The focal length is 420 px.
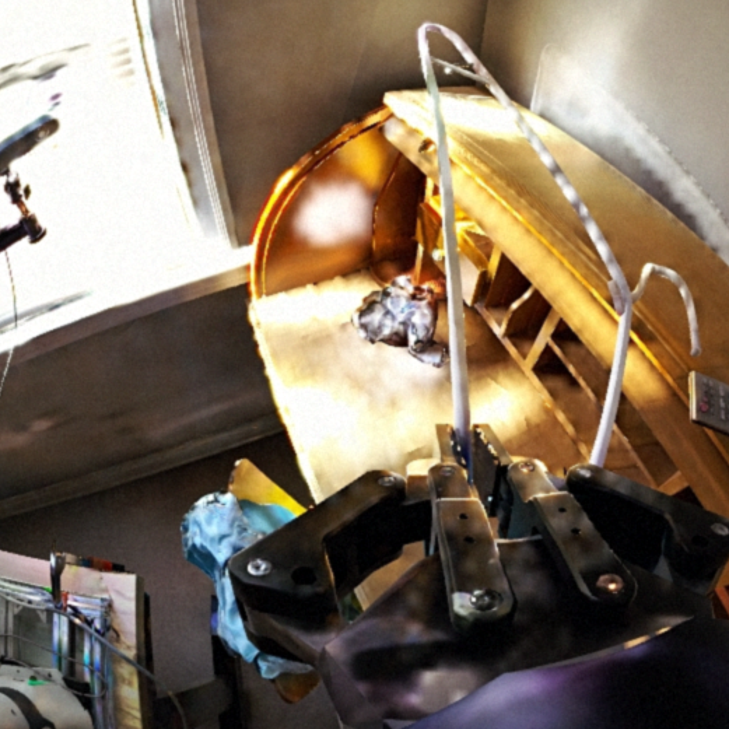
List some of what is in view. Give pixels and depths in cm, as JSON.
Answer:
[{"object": "remote control", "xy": [708, 393], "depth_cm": 26.0}, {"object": "clothes hanger", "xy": [456, 333], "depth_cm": 17.0}]

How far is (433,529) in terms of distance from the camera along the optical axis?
0.331 feet

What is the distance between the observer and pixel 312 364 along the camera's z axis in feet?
2.670

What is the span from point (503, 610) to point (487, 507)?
75 millimetres

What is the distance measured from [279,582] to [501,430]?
708 millimetres

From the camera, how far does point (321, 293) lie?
3.029 ft

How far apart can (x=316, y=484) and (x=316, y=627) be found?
2.050 ft

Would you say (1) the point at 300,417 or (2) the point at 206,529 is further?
(1) the point at 300,417

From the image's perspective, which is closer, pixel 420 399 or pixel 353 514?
pixel 353 514

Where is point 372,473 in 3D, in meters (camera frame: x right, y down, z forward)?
(0.002, 0.032, 0.120)

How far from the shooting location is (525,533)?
0.100m

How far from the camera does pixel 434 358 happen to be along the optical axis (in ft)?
2.676

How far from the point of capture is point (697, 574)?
69 mm

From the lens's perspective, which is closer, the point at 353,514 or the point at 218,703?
the point at 353,514

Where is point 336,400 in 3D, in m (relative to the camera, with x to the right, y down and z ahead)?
(-0.052, 0.067, 0.768)

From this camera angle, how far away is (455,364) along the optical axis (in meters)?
0.167

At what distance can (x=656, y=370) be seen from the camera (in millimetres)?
342

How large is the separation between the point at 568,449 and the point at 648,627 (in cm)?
72.6
